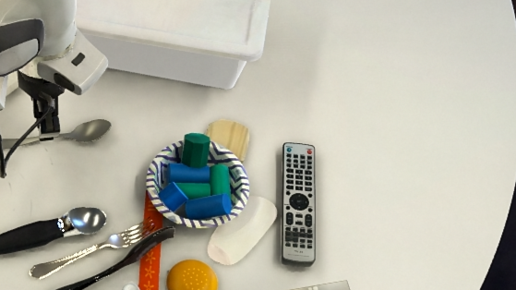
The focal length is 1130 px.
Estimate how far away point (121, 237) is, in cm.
162.2
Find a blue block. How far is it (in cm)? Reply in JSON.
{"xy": [205, 207], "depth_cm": 160.3}
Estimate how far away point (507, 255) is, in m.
2.536
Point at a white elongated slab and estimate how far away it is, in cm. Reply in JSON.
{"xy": [234, 242], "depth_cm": 163.4}
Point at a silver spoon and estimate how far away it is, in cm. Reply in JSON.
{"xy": [93, 134], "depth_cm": 169.9}
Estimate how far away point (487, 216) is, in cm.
169.4
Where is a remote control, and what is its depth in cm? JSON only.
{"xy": [303, 244], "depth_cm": 161.9}
